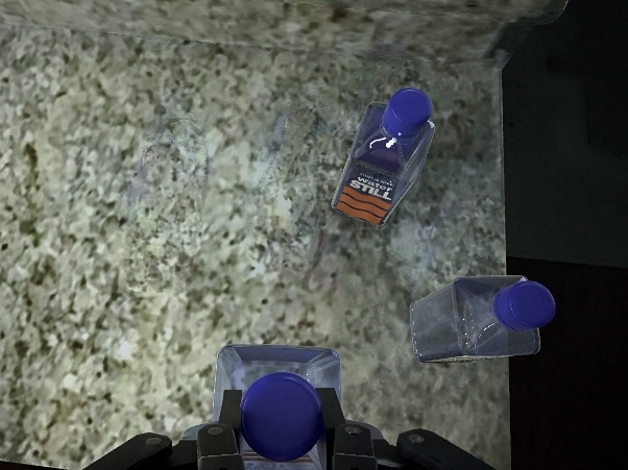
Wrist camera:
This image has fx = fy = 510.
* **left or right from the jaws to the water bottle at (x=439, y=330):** right
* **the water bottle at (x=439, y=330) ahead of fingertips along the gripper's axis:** 215 millimeters
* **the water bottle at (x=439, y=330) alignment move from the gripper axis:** 138 millimeters to the right; 27 millimeters down
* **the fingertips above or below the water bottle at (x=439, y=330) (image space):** below
